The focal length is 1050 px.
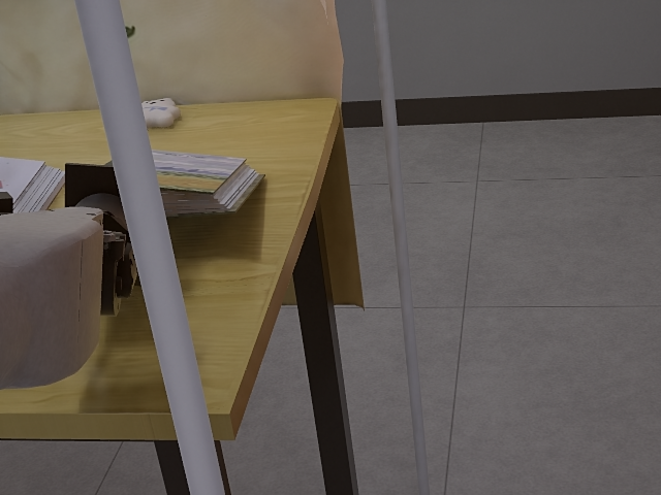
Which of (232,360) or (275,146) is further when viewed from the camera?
(275,146)

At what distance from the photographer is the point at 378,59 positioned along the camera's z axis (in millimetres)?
1323

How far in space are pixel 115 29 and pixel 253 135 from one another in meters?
0.768

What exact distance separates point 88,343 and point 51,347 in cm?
5.9

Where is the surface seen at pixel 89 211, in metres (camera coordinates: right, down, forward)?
(-0.170, -0.025, 0.738)

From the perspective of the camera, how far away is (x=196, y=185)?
946 millimetres

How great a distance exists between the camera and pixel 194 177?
3.200 ft

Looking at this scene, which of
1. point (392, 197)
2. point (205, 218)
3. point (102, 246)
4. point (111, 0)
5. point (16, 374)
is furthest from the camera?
point (392, 197)

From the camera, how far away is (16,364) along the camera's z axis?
1.910 feet

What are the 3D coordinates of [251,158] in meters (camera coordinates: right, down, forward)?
(-0.086, -0.098, 1.143)

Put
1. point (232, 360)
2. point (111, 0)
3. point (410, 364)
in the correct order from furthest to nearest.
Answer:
point (410, 364) → point (232, 360) → point (111, 0)

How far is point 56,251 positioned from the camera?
61.5cm

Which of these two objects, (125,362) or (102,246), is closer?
(102,246)

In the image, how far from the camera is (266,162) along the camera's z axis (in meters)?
1.128

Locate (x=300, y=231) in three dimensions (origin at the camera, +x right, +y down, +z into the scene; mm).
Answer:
(-29, -15, 999)

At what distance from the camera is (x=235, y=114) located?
4.142 feet

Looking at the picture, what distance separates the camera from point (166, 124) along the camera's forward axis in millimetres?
1247

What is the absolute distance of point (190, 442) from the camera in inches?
21.03

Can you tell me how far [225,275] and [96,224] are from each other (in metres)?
0.238

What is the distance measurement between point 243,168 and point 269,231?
0.353ft

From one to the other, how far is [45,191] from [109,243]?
41.4 cm

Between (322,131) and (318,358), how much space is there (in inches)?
13.30

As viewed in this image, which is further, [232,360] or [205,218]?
[205,218]
